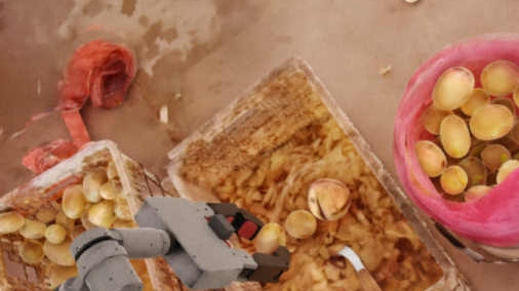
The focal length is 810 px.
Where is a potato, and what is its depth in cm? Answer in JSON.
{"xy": [321, 193], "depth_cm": 152.0}
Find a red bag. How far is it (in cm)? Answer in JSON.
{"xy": [106, 65], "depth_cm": 202.3}
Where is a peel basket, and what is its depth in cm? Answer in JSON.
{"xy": [293, 78], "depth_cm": 157.3}
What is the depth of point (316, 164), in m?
1.639
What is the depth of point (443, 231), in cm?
139.7
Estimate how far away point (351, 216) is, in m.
1.543
